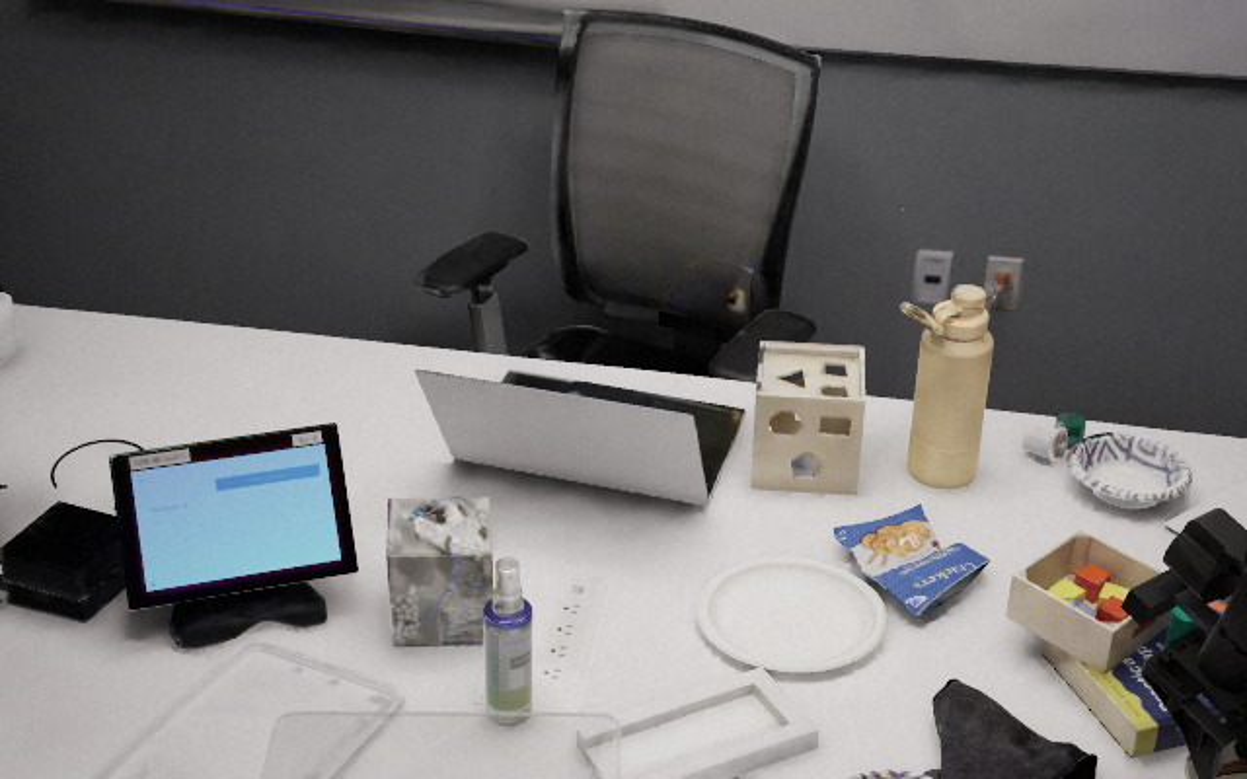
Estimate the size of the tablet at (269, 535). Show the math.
Physical size ≈ 25.4 cm
Edge pixels: (121, 556), (352, 524)
Size in pixels = √((352 - 121)² + (556 - 524)²) = 233 px
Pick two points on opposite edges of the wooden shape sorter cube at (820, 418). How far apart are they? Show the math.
Physical size ≈ 13.5 cm
Edge pixels: (754, 415), (862, 421)
Size in pixels = √((862 - 754)² + (421 - 415)²) = 108 px
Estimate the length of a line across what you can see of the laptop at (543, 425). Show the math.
Physical size ≈ 40.3 cm
Edge pixels: (428, 406), (728, 457)
Size in pixels = √((728 - 428)² + (457 - 406)²) = 304 px
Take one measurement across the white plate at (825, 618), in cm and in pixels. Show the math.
Physical size ≈ 21.9 cm
Edge pixels: (696, 614), (888, 614)
Size in pixels = 888 - 696 = 192 px
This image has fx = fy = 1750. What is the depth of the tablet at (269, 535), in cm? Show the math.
Depth = focal length · physical size / size in pixels = 1750 · 25.4 / 233 = 190.8 cm
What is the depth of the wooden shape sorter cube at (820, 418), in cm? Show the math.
Depth = focal length · physical size / size in pixels = 1750 · 13.5 / 108 = 218.8 cm
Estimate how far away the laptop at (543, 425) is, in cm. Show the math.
Depth = focal length · physical size / size in pixels = 1750 · 40.3 / 304 = 232.0 cm
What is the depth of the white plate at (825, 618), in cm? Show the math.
Depth = focal length · physical size / size in pixels = 1750 · 21.9 / 192 = 199.6 cm
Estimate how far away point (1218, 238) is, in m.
3.33
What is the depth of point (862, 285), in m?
3.48
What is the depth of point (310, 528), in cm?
197.9
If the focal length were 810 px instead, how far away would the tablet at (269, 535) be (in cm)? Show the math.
Depth = focal length · physical size / size in pixels = 810 · 25.4 / 233 = 88.3 cm
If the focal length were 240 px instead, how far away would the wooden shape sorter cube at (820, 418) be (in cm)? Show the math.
Depth = focal length · physical size / size in pixels = 240 · 13.5 / 108 = 30.0 cm
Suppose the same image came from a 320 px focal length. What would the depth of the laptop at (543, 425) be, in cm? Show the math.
Depth = focal length · physical size / size in pixels = 320 · 40.3 / 304 = 42.4 cm
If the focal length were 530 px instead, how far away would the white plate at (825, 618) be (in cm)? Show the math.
Depth = focal length · physical size / size in pixels = 530 · 21.9 / 192 = 60.5 cm
